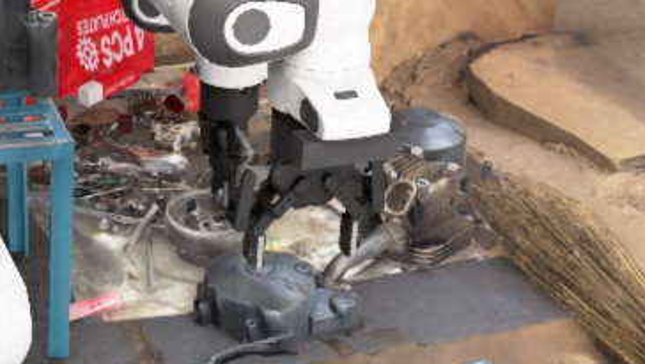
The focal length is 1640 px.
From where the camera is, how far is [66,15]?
2382 millimetres

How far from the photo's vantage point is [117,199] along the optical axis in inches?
85.49

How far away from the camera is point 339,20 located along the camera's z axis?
1.369 metres

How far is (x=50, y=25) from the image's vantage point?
1776 millimetres

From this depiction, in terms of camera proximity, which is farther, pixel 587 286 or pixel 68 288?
pixel 587 286

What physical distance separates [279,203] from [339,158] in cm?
9.6

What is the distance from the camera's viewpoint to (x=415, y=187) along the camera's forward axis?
209.6cm

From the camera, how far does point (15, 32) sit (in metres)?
1.786

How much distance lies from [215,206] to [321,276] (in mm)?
184

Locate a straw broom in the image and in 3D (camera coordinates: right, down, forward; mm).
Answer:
[621,327], at (358, 174, 2012)

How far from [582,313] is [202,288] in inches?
18.25

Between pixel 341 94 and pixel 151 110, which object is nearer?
pixel 341 94

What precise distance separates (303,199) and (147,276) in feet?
1.940

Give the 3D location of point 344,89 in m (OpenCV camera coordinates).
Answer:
(0.019, -0.078, 1.393)

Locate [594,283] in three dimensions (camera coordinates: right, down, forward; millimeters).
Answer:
(332, 123, 2042)

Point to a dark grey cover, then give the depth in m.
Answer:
(259,306), 1.920 m

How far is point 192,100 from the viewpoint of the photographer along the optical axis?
2468 millimetres

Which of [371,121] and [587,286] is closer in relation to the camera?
[371,121]

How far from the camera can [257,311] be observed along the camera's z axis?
1.921m
